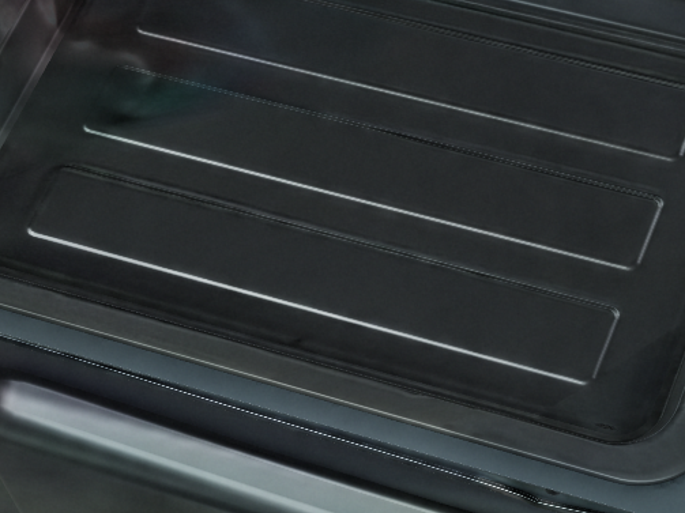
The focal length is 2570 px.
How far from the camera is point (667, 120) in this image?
0.67 metres

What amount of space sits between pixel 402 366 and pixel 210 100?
3.97 inches

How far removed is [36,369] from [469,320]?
0.11m

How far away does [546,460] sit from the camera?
1.981ft

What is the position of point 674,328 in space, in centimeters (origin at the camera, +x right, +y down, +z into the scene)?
(8.2, 1.8, 63.1)

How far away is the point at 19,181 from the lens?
0.69 meters

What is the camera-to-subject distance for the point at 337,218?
0.66m

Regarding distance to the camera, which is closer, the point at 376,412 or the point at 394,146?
the point at 376,412

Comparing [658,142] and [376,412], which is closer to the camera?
[376,412]

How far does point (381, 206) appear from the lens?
663mm

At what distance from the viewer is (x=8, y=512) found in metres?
0.76

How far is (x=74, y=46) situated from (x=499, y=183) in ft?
0.42

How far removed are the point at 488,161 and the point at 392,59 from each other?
44mm

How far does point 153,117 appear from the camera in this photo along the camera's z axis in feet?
2.26

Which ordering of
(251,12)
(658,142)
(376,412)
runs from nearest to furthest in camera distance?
(376,412) → (658,142) → (251,12)

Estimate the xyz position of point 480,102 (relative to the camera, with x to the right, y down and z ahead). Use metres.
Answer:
(0.036, -0.041, 0.676)

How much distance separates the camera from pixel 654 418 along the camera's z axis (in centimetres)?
61.8
